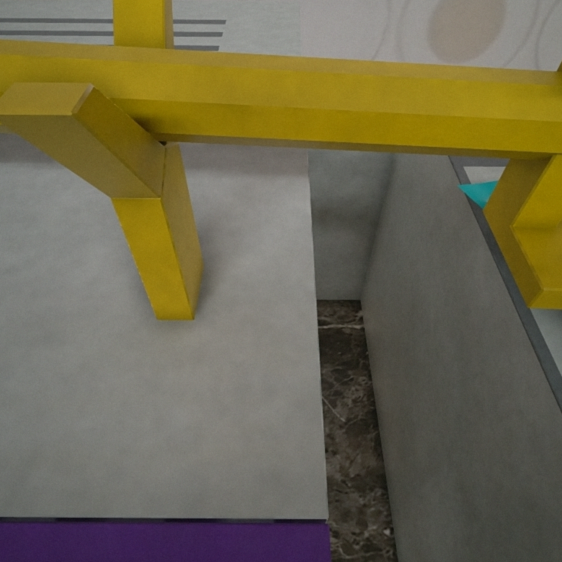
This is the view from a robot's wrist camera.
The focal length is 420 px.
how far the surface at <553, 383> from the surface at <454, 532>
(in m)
0.103 metres

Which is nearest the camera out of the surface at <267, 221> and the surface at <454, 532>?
The surface at <267, 221>

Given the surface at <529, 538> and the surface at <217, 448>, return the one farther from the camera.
The surface at <529, 538>

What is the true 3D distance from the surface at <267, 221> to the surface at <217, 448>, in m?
0.058 metres

